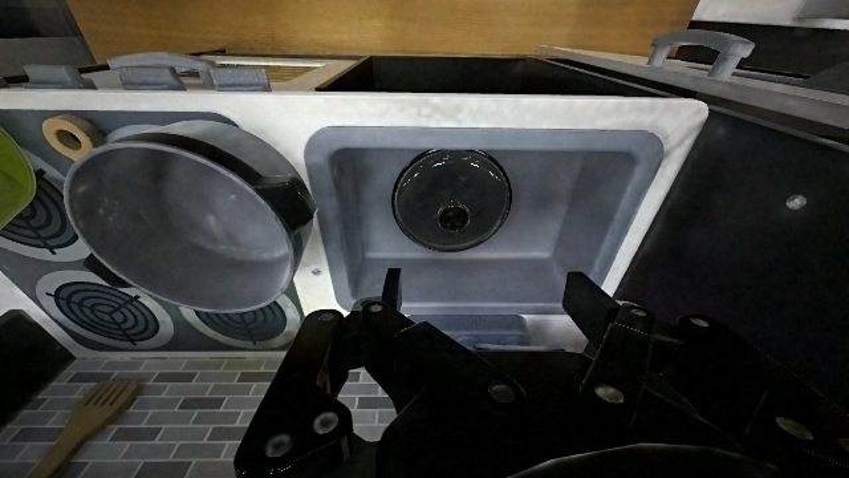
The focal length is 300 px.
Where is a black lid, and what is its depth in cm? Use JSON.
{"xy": [431, 209], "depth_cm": 29.8}
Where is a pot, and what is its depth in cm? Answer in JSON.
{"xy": [139, 202], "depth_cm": 21.2}
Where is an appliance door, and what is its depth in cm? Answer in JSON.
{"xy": [799, 102], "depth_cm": 16.4}
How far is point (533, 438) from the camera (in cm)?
6.7
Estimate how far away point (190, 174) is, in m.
0.218
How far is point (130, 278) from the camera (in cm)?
20.0
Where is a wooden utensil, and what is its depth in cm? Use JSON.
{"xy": [66, 148], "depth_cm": 19.8}
